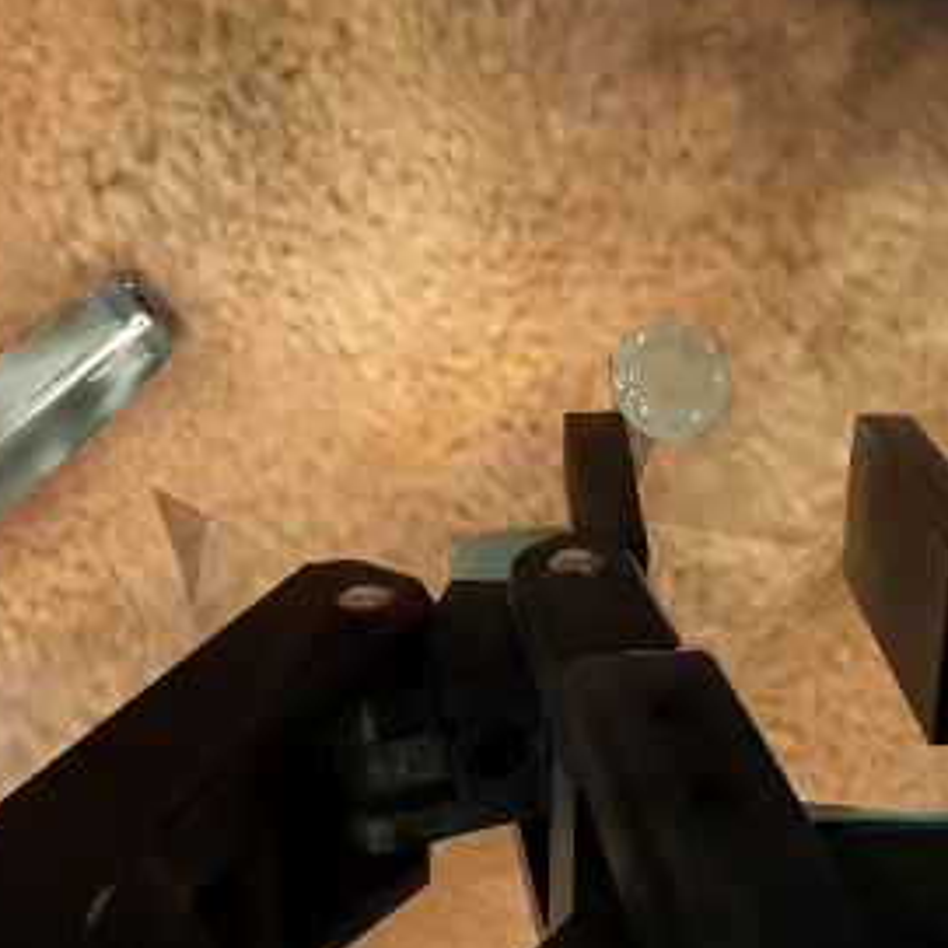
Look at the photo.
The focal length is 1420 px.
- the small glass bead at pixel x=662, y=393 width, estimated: 0.7 inches
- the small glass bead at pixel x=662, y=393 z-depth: 8.6 inches
